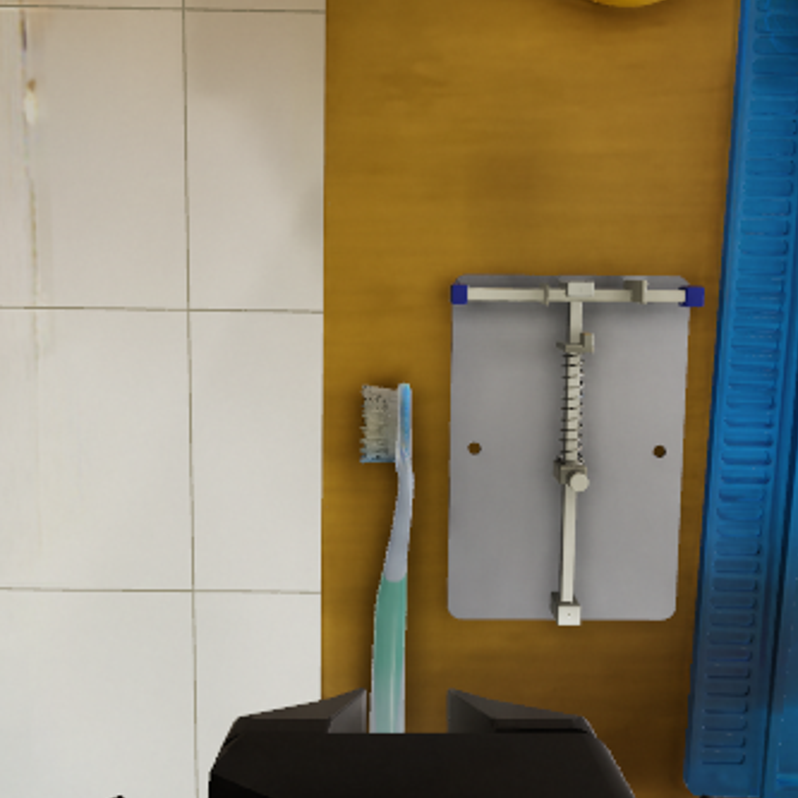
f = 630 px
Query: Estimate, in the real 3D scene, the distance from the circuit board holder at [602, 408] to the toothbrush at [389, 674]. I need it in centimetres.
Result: Straight line: 11.5 cm.
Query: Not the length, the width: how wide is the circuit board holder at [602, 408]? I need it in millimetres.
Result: I'd estimate 81 mm.
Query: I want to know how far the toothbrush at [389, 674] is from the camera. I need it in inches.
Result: Around 8.3 in.
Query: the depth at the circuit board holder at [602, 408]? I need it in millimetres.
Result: The depth is 217 mm.
